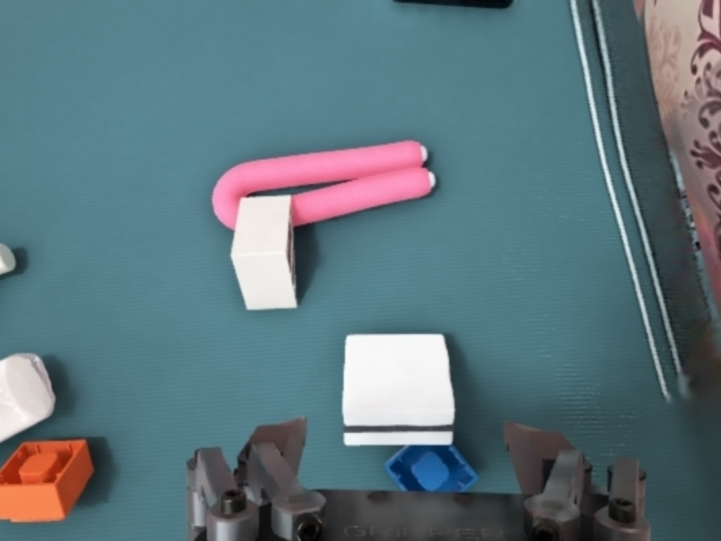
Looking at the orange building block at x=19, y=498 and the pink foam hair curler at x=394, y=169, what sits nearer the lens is the orange building block.
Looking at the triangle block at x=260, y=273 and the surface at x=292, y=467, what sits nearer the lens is the surface at x=292, y=467.
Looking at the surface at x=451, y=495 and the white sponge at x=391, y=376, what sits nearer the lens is the surface at x=451, y=495.
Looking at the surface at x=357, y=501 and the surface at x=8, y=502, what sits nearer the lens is the surface at x=357, y=501.
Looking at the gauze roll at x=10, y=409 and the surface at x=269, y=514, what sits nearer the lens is the surface at x=269, y=514.
